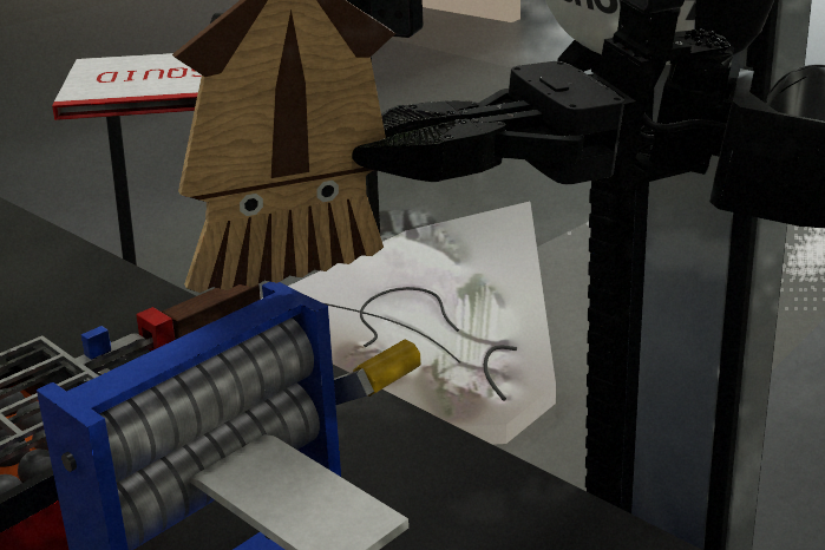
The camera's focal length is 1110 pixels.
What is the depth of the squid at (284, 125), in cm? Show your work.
Actual span ~ 11.5 cm
Endpoints: (191, 129), (382, 121)
Apparent span = sqrt((382 - 191)**2 + (129 - 121)**2) = 191 px
Distance = focal length * actual span / apparent span = 1110 * 11.5 / 191 = 66.8 cm
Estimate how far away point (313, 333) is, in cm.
68.0
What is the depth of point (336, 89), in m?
0.646
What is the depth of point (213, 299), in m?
0.912
